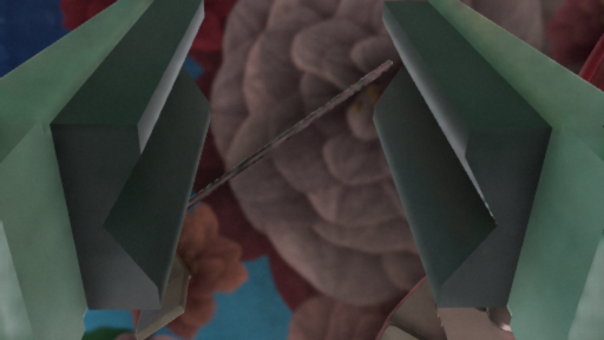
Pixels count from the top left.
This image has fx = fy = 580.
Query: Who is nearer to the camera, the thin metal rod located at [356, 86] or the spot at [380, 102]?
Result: The spot at [380, 102]
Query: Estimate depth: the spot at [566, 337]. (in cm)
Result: 5 cm
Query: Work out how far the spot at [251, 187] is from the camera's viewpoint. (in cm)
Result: 16 cm
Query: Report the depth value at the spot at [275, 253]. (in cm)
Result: 16 cm
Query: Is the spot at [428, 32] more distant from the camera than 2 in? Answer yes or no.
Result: Yes
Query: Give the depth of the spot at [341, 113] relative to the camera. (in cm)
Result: 16 cm
